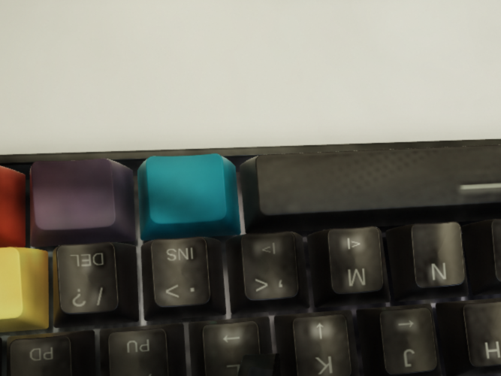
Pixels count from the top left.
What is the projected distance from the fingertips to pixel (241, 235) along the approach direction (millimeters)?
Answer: 7 mm.
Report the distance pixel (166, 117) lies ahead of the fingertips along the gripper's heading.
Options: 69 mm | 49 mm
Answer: 49 mm
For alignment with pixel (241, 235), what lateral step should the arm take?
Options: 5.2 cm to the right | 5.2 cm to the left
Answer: 5.2 cm to the left
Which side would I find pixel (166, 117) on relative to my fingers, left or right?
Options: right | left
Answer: left
